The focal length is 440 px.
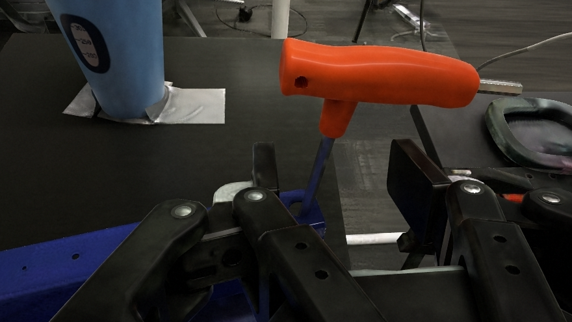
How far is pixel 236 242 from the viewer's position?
0.363 feet

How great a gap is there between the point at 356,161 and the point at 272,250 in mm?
1617

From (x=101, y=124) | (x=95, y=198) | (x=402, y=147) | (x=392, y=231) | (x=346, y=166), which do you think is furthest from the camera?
(x=346, y=166)

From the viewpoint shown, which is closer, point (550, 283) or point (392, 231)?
point (550, 283)

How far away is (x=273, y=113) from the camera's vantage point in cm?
39.1

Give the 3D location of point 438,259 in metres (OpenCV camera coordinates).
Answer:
(0.044, 0.028, 0.128)

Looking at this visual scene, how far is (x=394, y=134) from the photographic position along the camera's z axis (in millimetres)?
1793

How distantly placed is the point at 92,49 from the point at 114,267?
0.26m

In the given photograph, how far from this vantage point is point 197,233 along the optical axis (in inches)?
4.07

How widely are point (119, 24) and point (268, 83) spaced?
15.8 centimetres

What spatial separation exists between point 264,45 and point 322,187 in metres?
0.19

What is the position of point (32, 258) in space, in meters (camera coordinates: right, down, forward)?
(-0.114, 0.044, 0.194)

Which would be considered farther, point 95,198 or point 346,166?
point 346,166

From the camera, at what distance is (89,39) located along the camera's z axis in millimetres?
300

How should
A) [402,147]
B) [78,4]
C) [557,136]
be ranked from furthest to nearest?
[557,136]
[78,4]
[402,147]

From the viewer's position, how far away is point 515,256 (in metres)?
0.09

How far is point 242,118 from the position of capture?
0.38m

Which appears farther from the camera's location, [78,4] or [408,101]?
[78,4]

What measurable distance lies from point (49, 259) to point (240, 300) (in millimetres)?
118

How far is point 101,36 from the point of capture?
298mm

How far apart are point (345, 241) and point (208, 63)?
0.760 ft

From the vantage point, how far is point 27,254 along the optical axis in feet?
0.64

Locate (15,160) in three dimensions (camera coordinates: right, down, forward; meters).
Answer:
(-0.211, 0.000, 0.336)
